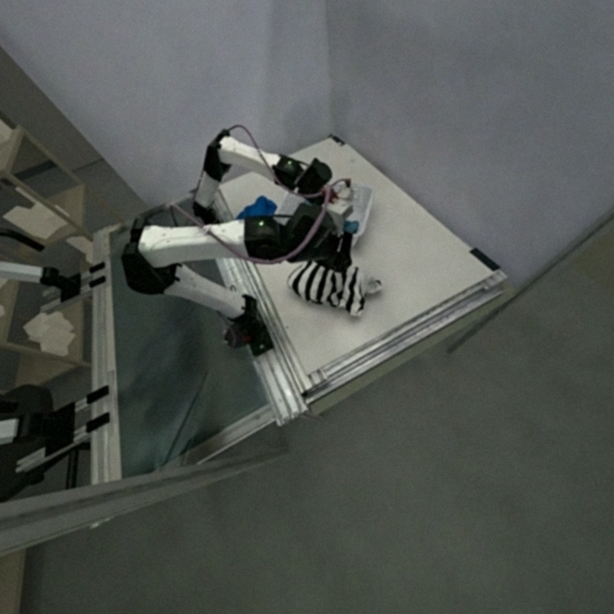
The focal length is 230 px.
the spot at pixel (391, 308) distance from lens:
74.4 centimetres
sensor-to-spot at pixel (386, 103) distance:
89.2 centimetres
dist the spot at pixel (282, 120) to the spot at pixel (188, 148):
48.3 centimetres
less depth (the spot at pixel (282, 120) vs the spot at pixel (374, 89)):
the spot at pixel (374, 89)
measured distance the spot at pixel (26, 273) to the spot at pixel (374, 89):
151.9 centimetres
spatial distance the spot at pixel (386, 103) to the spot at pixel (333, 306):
84.0 centimetres
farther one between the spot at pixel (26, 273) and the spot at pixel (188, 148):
the spot at pixel (188, 148)
